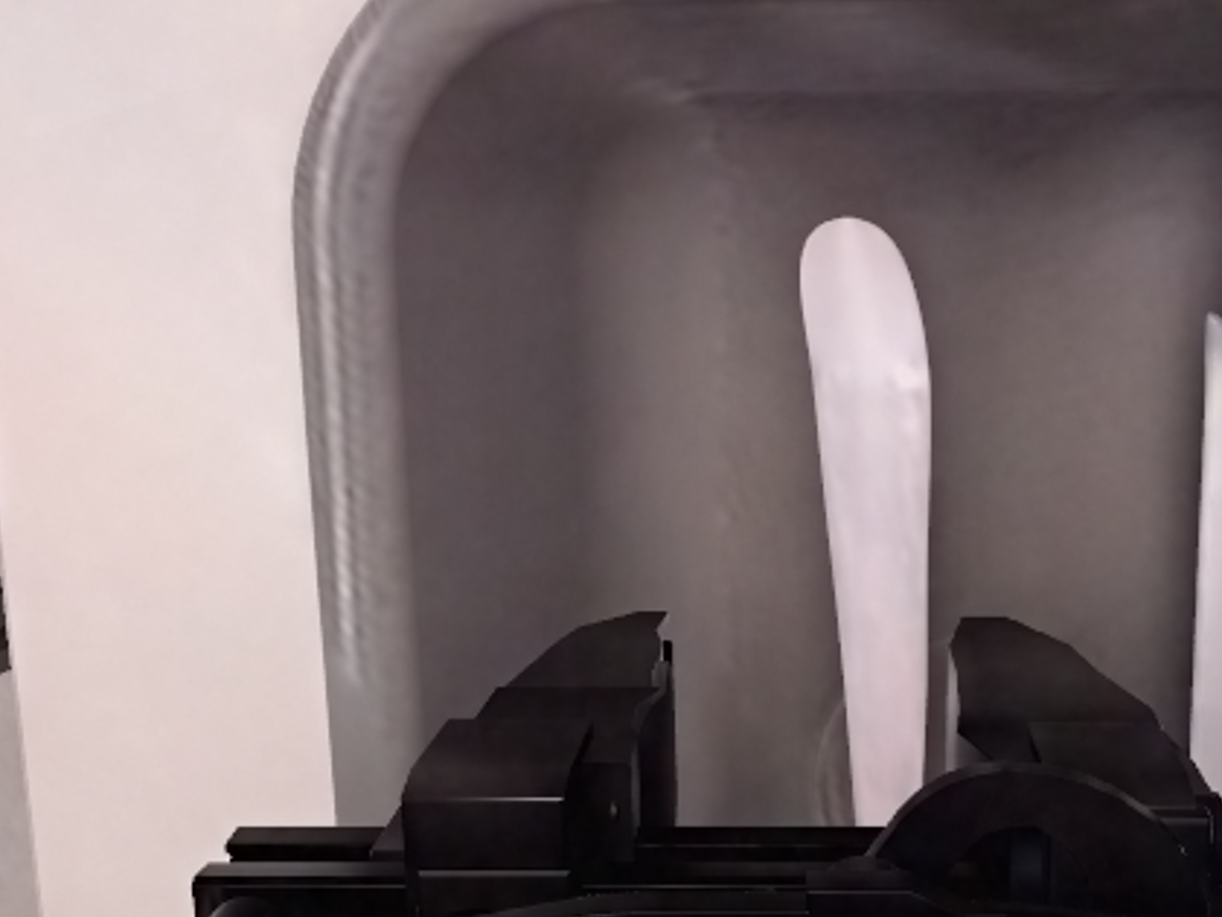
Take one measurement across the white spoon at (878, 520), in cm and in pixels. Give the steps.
Physical size ≈ 1.4 cm
Edges: (826, 526), (927, 515)
Size in the image = √((927 - 826)² + (526 - 515)²) = 102 px
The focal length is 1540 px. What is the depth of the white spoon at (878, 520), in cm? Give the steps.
Distance = focal length · physical size / size in the image = 1540 · 1.4 / 102 = 21.1 cm
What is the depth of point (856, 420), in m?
0.213
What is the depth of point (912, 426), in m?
0.213
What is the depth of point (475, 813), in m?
0.118
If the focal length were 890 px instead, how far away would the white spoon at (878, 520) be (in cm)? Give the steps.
Distance = focal length · physical size / size in the image = 890 · 1.4 / 102 = 12.2 cm
